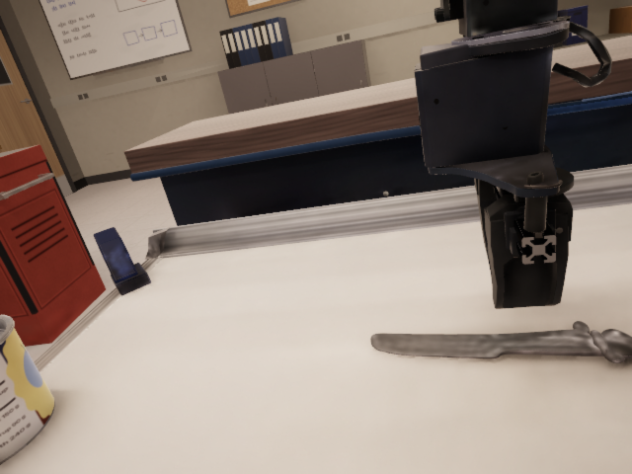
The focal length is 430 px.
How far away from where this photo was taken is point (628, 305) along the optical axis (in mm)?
229

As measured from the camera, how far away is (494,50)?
0.487 feet

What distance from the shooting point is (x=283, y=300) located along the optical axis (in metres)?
0.31

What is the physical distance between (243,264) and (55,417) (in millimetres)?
176

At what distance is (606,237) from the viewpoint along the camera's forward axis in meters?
0.30

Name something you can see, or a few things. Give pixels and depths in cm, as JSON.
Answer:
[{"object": "grey knife", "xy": [525, 344], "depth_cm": 21.3}]

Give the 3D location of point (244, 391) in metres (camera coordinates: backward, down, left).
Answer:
(-0.229, 0.082, 0.038)

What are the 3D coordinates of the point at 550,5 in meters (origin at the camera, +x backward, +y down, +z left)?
(-0.146, -0.078, -0.079)

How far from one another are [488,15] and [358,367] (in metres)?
0.17

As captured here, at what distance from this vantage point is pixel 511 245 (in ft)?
0.52

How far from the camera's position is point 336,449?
0.18 meters

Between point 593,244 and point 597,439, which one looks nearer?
point 597,439

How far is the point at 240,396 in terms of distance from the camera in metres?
0.23

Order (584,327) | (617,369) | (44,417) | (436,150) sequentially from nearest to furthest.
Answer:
(436,150) → (617,369) → (584,327) → (44,417)

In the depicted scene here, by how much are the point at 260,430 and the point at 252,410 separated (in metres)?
0.01

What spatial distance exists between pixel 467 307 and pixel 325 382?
0.318 feet

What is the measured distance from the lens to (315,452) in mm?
185

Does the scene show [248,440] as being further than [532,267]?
Yes
